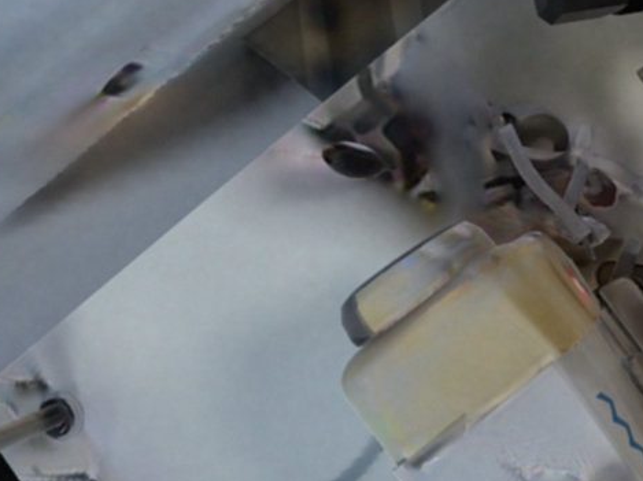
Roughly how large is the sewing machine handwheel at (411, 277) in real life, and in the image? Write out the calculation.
Real size ~ 8.6 cm
Edges: (344, 329), (479, 227)
Size in the image = sqrt((479 - 344)**2 + (329 - 227)**2) = 169 px
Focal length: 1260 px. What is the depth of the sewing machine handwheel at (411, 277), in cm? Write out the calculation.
Depth = focal length * real size / size in the image = 1260 * 8.6 / 169 = 64.1 cm
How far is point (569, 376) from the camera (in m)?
0.599
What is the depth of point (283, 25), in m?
0.957
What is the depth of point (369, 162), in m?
0.760
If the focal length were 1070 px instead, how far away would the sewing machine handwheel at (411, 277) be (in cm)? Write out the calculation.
Depth = focal length * real size / size in the image = 1070 * 8.6 / 169 = 54.4 cm
